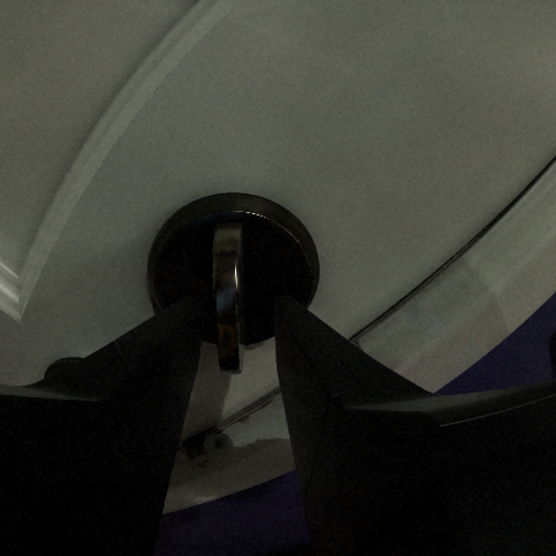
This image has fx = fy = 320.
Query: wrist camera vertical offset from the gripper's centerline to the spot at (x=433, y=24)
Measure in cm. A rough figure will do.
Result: Up 9 centimeters
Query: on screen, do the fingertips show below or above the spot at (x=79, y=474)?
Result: Above
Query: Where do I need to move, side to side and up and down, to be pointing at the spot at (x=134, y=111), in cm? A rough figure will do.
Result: Left 3 centimeters; up 6 centimeters
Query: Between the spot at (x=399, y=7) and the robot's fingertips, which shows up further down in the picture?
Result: The robot's fingertips
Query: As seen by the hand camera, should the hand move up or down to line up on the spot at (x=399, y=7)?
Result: Up
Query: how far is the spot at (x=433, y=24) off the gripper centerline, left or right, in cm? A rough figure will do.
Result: Right 6 centimeters
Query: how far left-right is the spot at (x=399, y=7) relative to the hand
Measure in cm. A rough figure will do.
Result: Right 5 centimeters
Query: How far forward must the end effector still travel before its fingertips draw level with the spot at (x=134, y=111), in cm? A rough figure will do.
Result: 2 centimeters
